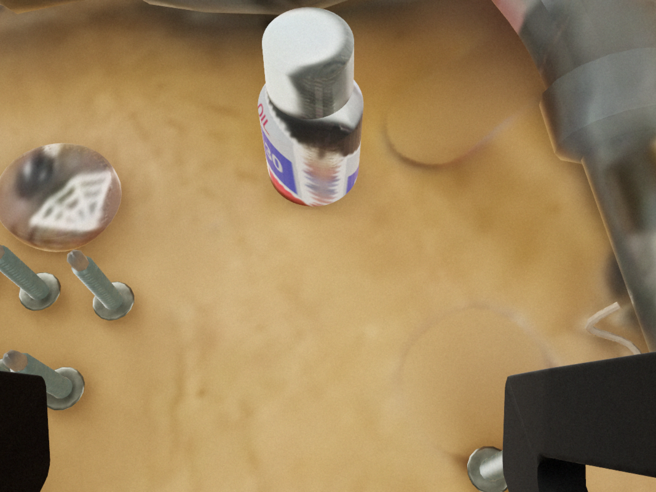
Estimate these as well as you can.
Give the depth of the screw at (39, 296) relative to the camera. Use cm.
Answer:
approximately 21.4cm
Estimate depth: the grey drill at (604, 120). Use cm.
Answer:
approximately 20.8cm
Which one is more distant from the lens: the spot at pixel (597, 406) or the spot at pixel (272, 178)?
Answer:
the spot at pixel (272, 178)
the depth at the spot at pixel (537, 12) (cm)?
Answer:
approximately 22.8cm
In this image, which is closer: the spot at pixel (126, 301) or the spot at pixel (297, 14)?
Answer:
the spot at pixel (297, 14)
Kindly provide the distance between the spot at pixel (597, 406) and the screw at (39, 296). Use cm.
Answer:
approximately 19.5cm
How far into the scene is the spot at pixel (21, 160), counting from the camera (cm)?
Answer:
approximately 23.2cm
Say the depth of the spot at pixel (622, 189). Use cm.
Answer:
approximately 21.0cm
